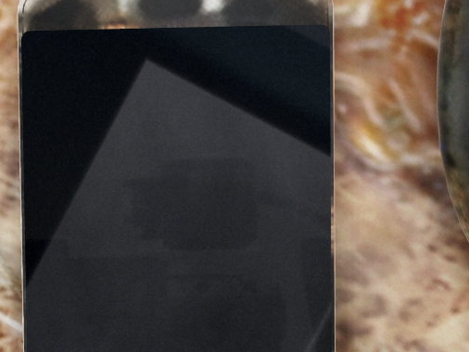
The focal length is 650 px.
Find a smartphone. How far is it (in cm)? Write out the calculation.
Position in the image: (131, 148)
Endpoints: (21, 232), (334, 228)
Apparent size = sqrt((334 - 21)**2 + (232 - 228)**2) = 313 px
Real size ~ 7.0 cm
Depth = focal length * real size / apparent size = 650 * 7.0 / 313 = 14.5 cm
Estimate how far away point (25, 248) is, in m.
0.15
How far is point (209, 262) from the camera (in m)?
0.15
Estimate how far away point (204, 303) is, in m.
0.15
